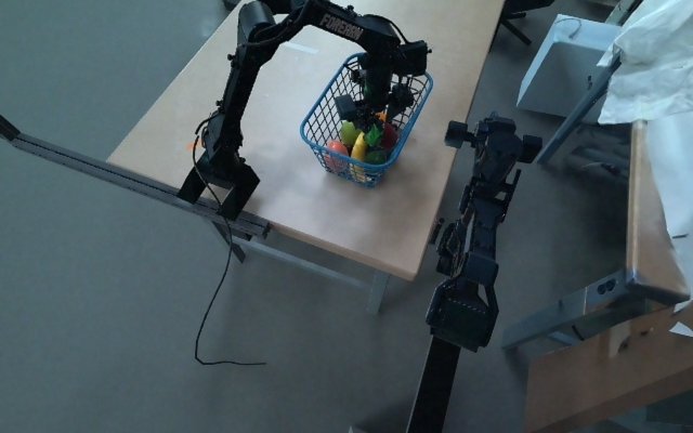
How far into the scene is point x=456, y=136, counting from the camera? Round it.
76 cm
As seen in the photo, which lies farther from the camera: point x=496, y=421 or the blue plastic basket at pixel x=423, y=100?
point x=496, y=421
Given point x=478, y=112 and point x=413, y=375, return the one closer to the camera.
point x=413, y=375
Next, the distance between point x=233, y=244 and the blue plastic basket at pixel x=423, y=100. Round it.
116 cm
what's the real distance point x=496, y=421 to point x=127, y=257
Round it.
192 cm
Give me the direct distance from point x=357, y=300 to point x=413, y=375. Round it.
42 cm
